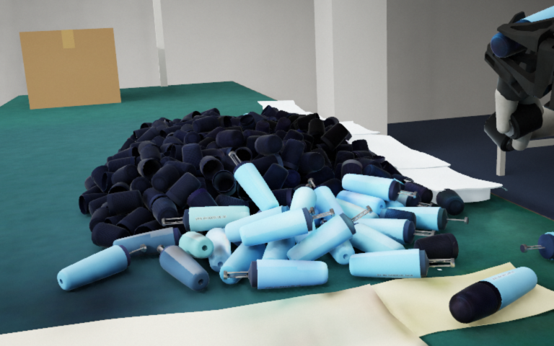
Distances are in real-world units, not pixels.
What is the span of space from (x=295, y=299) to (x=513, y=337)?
0.236m

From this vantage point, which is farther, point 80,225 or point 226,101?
point 226,101

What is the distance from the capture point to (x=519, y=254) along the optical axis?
817 millimetres

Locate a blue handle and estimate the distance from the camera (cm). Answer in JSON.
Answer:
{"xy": [264, 280], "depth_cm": 73.2}

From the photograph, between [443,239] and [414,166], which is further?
[414,166]

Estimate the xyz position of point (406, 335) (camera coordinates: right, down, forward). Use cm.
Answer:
(13.0, 16.3, 61.2)

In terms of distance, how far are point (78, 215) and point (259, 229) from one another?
1.481ft

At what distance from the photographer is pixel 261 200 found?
918 millimetres

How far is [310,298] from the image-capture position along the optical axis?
0.707 metres

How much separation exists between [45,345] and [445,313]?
0.422 meters

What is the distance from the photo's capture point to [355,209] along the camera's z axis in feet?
3.118

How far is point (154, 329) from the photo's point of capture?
65.0cm

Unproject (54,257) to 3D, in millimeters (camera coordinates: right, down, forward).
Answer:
(-324, 124, 890)

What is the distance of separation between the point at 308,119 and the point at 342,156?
0.335m

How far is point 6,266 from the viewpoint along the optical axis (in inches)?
34.05

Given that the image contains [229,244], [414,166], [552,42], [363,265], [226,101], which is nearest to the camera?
[552,42]

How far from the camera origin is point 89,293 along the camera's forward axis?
30.00 inches

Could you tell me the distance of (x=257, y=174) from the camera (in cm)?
94.1
